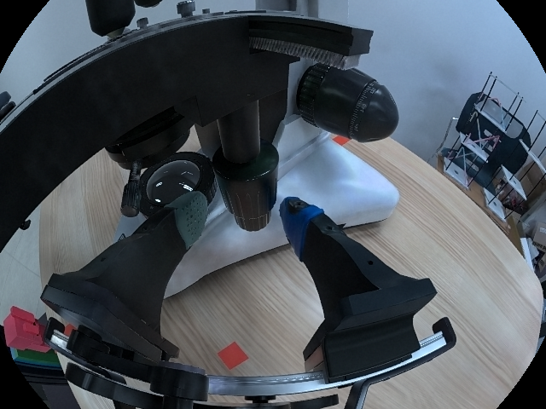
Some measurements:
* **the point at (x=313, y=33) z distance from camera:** 3.3 cm
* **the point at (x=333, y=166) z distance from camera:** 19.6 cm
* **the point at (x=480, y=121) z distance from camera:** 58.1 cm
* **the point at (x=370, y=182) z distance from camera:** 19.6 cm
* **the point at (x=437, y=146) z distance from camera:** 101.5 cm
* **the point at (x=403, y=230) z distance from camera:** 21.5 cm
